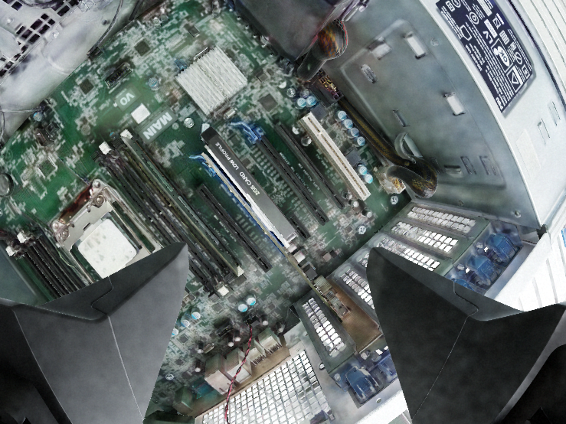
1. Range to the point at 291,236?
around 21.0 cm
2. What's the camera's distance to the installed ram stick near 141,154?
around 22.3 cm
3. Okay, the silver cpu chip near 114,249 versus the point at 502,135: which one's closer to the camera?
the point at 502,135
4. If you stretched a string from the installed ram stick near 141,154 straight to the graphics card near 277,221, how long would it be?
around 11.5 cm
5. Depth of the graphics card near 277,221 from the viewer?
around 19.9 cm
6. which one is more distant the point at 548,203 or the point at 70,21
the point at 70,21
7. Find the distance between the silver cpu chip near 114,249 and the point at 346,62.
around 23.5 cm
